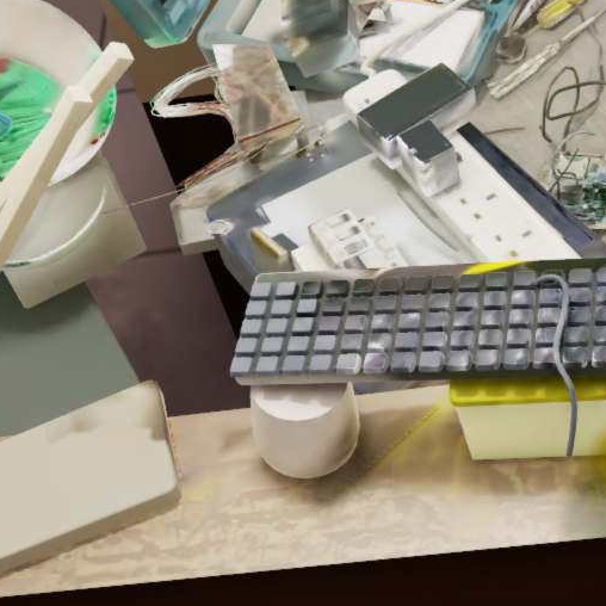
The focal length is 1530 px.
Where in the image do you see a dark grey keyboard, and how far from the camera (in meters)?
(394,303), 1.118 meters

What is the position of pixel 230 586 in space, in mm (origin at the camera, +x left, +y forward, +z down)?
(54, 1139, 211)

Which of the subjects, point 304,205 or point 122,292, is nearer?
point 304,205

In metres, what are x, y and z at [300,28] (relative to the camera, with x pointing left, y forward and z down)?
(0.003, 1.557, -0.280)

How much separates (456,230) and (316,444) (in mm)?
294

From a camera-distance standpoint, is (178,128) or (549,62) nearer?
(549,62)

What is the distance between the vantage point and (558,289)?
1089 mm

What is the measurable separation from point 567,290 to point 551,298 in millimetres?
17

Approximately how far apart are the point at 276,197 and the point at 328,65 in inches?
8.43

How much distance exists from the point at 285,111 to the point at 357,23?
137 millimetres

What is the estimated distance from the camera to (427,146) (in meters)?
1.32

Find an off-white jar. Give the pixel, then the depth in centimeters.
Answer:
[283, 414], 110.7 centimeters

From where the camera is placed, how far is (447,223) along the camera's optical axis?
1.34 m

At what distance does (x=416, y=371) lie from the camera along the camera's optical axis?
1081mm

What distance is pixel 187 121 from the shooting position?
2175 millimetres

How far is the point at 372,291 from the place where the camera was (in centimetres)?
113.5

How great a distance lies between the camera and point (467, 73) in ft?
5.01

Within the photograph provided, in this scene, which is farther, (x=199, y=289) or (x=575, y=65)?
(x=199, y=289)

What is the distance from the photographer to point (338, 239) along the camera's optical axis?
1.28 metres
